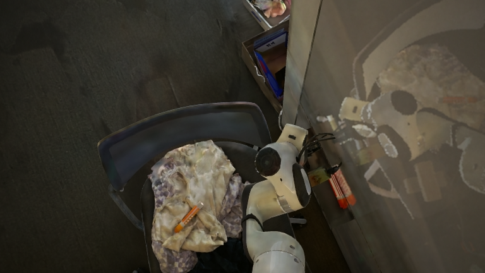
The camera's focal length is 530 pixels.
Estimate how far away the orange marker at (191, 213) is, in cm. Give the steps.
Real size ≈ 9.8 cm
Edge pixels: (181, 225), (202, 202)
Apparent size = sqrt((202 - 181)^2 + (225 - 202)^2) = 31 px
Distance from the camera = focal length * real size / apparent size = 530 * 9.8 / 31 = 167.5 cm
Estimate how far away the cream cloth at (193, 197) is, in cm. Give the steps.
Real size ≈ 37.1 cm
Edge pixels: (187, 250), (200, 142)
Apparent size = sqrt((200 - 187)^2 + (250 - 142)^2) = 109 px
Distance from the camera = focal length * real size / apparent size = 530 * 37.1 / 109 = 180.4 cm
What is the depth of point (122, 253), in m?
2.51
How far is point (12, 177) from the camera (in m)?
2.60
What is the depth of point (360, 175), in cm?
123.0
